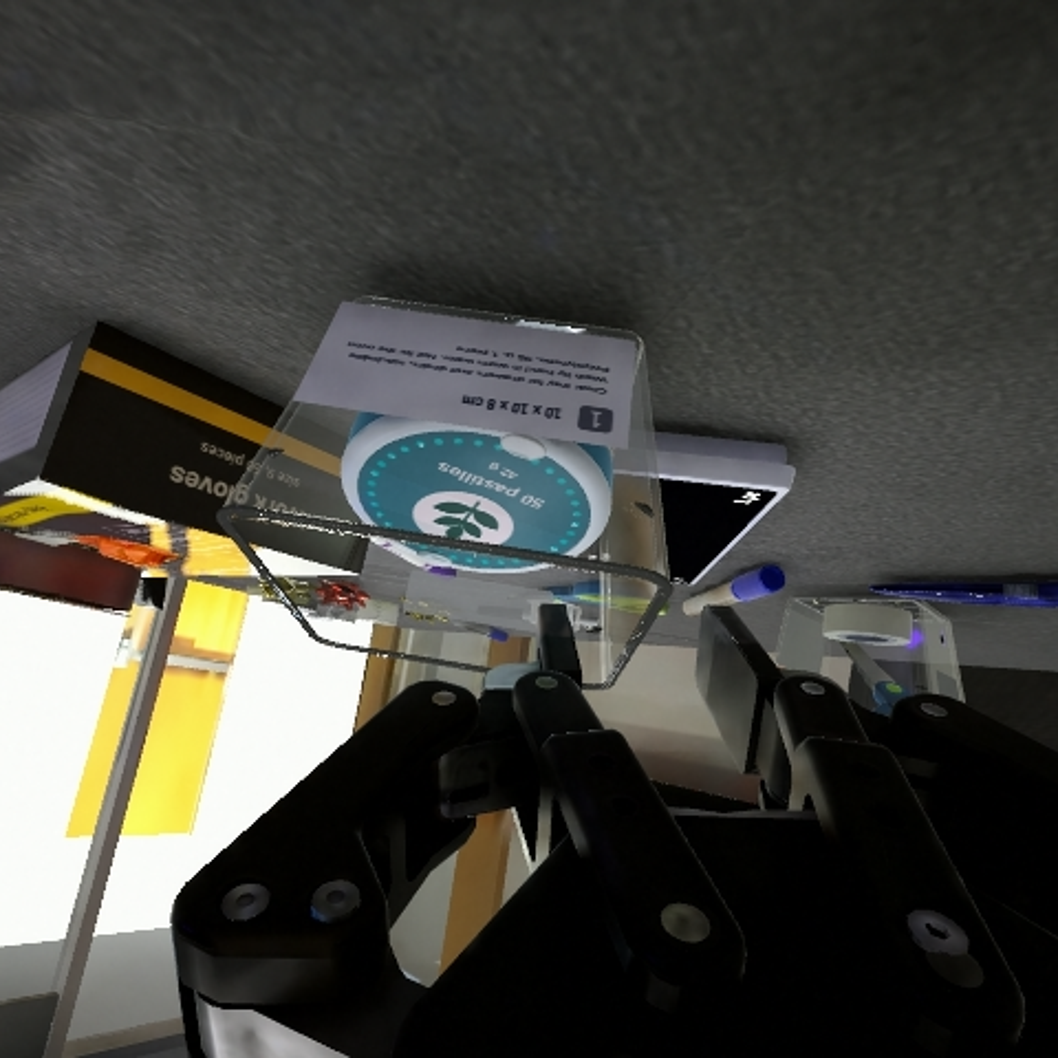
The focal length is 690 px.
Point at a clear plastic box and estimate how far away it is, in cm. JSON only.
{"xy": [470, 435], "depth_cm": 15.9}
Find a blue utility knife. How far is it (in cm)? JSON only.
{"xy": [946, 591], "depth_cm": 37.3}
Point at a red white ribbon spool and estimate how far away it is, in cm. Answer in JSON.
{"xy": [67, 565], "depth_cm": 34.7}
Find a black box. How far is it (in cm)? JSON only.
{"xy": [67, 457], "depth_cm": 22.5}
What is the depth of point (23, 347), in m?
0.268
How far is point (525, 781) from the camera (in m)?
0.122
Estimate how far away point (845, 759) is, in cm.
9.6
